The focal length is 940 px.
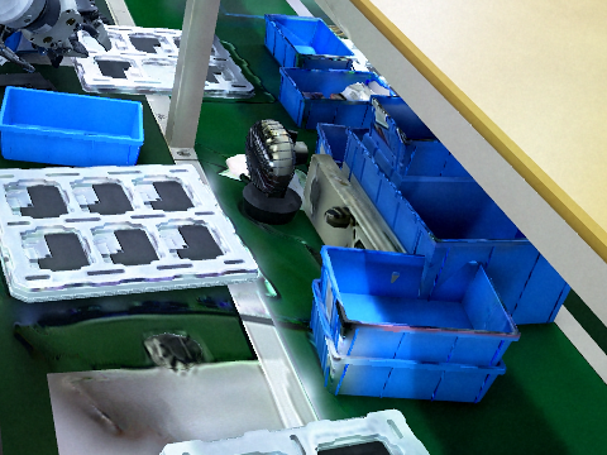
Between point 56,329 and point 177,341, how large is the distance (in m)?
0.140

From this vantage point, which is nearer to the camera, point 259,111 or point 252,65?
point 259,111

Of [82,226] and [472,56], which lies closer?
[472,56]

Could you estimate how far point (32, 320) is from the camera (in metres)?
1.092

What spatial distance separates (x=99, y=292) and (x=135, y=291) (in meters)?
0.047

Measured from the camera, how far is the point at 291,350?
1.148 m

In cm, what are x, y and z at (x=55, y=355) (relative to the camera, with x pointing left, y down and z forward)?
(27.7, 14.3, 105.0)

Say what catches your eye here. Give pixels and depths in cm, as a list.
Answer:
- white metal post (177, 124): 149.1 cm
- blue bin (347, 372): 107.3 cm

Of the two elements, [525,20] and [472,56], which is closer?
[472,56]

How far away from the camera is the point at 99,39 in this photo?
1245mm

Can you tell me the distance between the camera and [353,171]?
4.471 ft

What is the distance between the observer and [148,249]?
1.242 m

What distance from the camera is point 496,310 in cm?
112.9

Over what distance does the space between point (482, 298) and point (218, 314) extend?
328mm

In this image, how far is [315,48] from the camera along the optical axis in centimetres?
201.3

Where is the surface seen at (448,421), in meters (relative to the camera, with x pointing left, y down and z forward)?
(-0.168, 0.226, 1.099)

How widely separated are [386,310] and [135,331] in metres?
0.306

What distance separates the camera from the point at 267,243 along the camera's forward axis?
1340 mm
